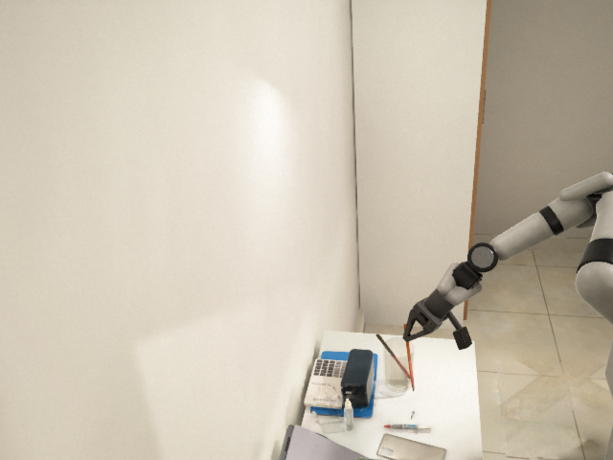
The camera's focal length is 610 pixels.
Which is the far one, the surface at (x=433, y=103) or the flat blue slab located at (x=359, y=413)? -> That's the surface at (x=433, y=103).
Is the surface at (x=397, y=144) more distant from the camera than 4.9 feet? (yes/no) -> yes
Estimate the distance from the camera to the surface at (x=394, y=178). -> Somewhere near 8.6 feet.
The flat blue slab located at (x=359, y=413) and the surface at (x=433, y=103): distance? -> Approximately 4.5 feet.
